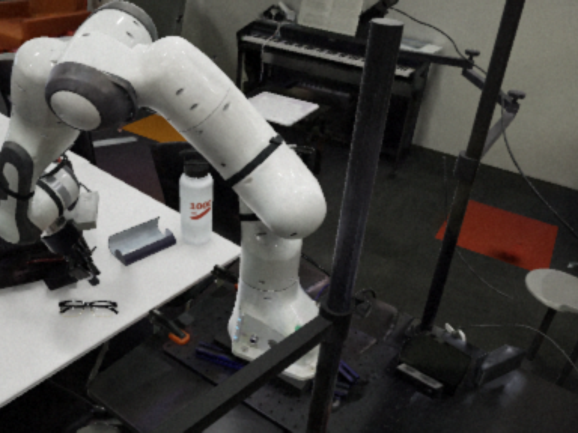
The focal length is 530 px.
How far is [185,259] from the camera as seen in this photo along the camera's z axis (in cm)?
146.0

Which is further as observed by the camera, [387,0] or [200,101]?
[387,0]

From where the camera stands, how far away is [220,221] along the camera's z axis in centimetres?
203.2

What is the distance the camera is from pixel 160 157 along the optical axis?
1.997m

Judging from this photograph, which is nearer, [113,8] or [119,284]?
[113,8]

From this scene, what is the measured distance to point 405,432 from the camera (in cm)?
95.3

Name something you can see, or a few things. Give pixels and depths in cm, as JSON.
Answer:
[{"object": "glasses case", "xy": [118, 245], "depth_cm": 146.6}, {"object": "white water bottle", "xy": [196, 224], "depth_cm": 147.8}, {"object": "robot desk", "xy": [181, 381], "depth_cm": 99.8}]

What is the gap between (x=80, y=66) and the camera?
67.2cm

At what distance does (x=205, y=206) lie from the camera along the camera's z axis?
1.459m

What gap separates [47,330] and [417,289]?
187.3 centimetres

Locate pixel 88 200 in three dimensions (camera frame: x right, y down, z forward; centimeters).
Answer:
(-45.3, -3.6, 117.5)

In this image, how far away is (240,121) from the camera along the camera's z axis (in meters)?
0.764

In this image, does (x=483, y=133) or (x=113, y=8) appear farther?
(x=483, y=133)

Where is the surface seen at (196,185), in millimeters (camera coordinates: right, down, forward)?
(-250, -83, 1413)

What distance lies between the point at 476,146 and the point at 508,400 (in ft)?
1.662

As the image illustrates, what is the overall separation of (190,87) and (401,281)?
2.139 m

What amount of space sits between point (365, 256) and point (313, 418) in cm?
217.6

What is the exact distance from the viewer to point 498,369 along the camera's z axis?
3.497 ft
